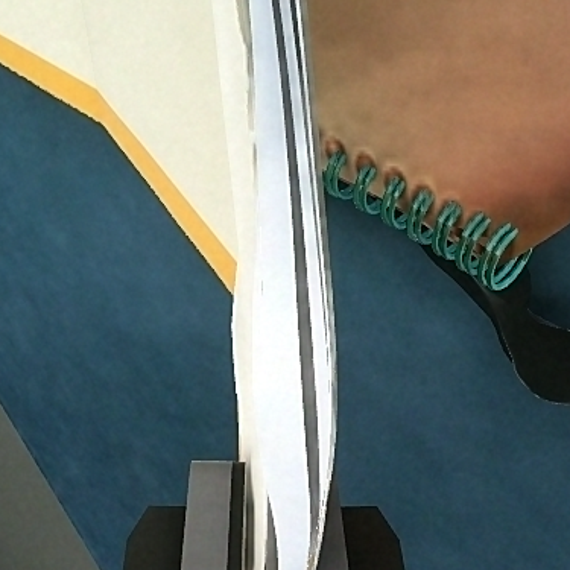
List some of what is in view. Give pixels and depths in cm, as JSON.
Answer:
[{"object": "dark backpack", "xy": [555, 354], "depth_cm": 16.2}]

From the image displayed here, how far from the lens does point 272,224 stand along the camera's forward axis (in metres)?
0.060

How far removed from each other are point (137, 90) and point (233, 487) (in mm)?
92

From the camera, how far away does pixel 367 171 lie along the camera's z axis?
0.170 meters

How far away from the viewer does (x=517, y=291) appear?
0.560 feet

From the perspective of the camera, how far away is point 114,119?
19.8cm

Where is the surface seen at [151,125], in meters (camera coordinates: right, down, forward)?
(-0.025, -0.029, 0.177)

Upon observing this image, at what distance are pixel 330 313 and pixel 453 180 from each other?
92 mm

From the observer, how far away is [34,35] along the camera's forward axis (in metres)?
0.210

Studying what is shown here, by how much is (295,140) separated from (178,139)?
0.111 metres

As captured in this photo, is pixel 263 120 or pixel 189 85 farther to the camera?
pixel 189 85

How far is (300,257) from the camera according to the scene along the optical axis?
6.6 cm

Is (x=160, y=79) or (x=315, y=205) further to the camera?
(x=160, y=79)

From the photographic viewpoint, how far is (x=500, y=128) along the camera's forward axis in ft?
0.478

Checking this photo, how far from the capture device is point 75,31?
0.645 ft

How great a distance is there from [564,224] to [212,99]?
0.054 meters

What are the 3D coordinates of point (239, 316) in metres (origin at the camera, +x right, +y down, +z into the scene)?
(-0.005, 0.003, 0.104)

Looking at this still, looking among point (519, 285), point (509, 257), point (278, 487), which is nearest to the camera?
point (278, 487)
